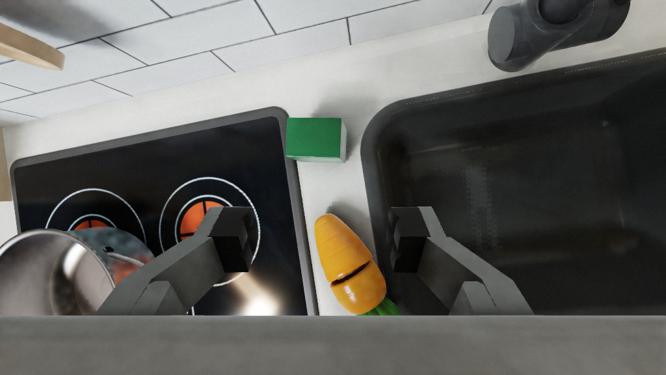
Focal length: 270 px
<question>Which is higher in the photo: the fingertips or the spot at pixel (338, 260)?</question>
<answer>the fingertips</answer>
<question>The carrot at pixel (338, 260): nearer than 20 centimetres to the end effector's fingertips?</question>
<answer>yes</answer>
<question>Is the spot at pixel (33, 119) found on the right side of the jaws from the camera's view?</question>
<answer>no</answer>
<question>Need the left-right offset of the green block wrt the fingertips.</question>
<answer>left by 0.6 centimetres</answer>
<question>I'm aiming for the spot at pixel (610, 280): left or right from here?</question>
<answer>right</answer>
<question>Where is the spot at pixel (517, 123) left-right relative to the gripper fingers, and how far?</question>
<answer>right by 17.1 centimetres</answer>
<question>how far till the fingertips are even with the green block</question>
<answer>about 8.4 centimetres</answer>
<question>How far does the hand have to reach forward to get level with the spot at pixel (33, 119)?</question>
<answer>about 16.5 centimetres</answer>
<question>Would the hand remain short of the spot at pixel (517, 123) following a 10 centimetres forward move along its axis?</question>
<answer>yes</answer>
